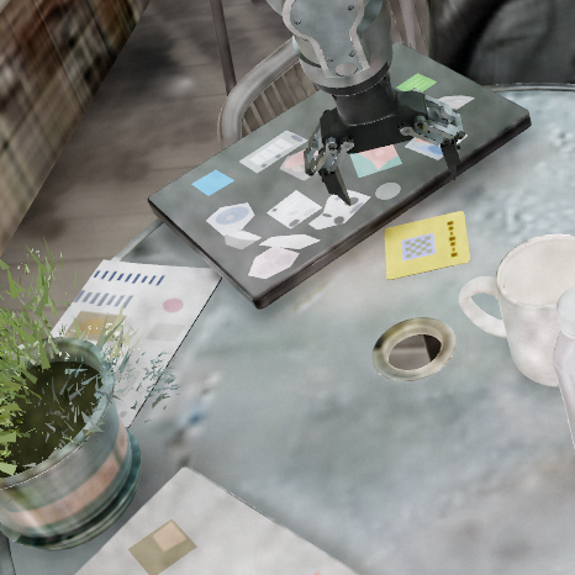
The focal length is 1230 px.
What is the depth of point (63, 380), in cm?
103.0
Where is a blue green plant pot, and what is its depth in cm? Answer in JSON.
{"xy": [47, 410], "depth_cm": 100.7}
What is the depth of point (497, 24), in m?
1.49
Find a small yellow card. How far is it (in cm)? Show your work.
Location: (420, 249)
Opposite edges: (385, 254), (467, 236)
Size in pixels = √((467 - 385)² + (254 - 236)²) = 84 px
Physical size ≈ 8.2 cm
Distance from the camera = focal length · physical size / size in pixels = 1230 · 8.2 / 84 = 120.1 cm
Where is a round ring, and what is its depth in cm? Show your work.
Location: (447, 333)
Opposite edges: (374, 366), (454, 332)
Size in pixels = √((454 - 374)² + (366 - 332)²) = 87 px
Physical size ≈ 7.7 cm
Distance from the camera = focal length · physical size / size in pixels = 1230 · 7.7 / 87 = 108.9 cm
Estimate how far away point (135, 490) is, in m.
1.03
